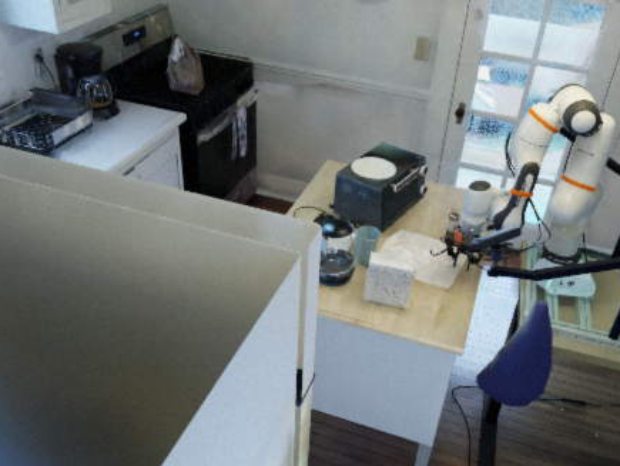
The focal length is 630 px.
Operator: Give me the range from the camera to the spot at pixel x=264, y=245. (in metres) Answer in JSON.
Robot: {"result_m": 0.89}
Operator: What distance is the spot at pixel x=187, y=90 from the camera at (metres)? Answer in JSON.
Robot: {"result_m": 3.35}
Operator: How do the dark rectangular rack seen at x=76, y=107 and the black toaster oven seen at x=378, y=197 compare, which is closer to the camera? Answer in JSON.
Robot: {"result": "black toaster oven"}
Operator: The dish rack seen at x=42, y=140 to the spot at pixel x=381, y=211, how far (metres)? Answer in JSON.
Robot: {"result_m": 1.63}
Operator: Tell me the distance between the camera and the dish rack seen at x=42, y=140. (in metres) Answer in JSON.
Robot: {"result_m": 2.93}
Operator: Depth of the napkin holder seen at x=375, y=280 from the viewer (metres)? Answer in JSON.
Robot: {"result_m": 2.04}
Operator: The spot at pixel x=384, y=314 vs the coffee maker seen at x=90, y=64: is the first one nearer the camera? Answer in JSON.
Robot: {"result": true}
